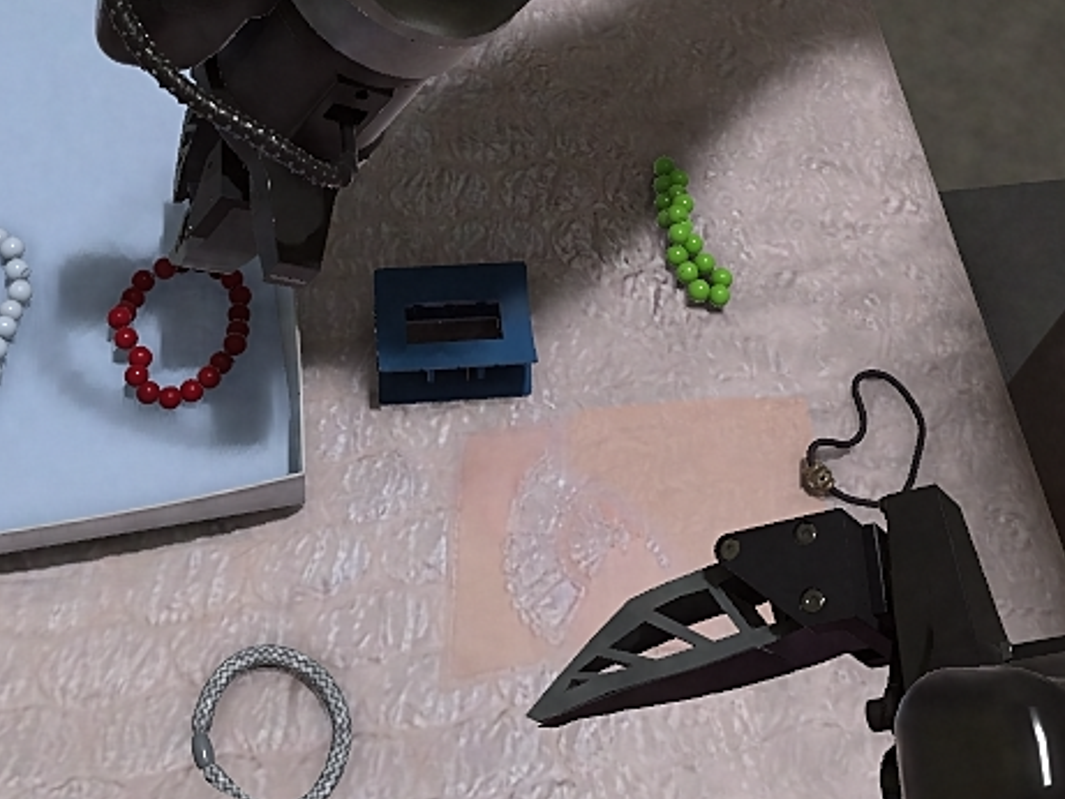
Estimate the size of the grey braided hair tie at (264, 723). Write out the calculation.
Actual span ≈ 6.0 cm
Edges: (201, 692), (345, 764)
Span in the image = √((345 − 201)² + (764 − 692)²) = 161 px
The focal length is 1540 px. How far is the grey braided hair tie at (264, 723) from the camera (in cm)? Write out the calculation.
Distance = focal length × actual span ÷ span in the image = 1540 × 6.0 ÷ 161 = 57.4 cm
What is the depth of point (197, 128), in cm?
59.4
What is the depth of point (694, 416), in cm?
66.1
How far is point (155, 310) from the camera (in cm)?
65.3
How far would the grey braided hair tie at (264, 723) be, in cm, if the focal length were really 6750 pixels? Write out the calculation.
Distance = focal length × actual span ÷ span in the image = 6750 × 6.0 ÷ 161 = 251.6 cm
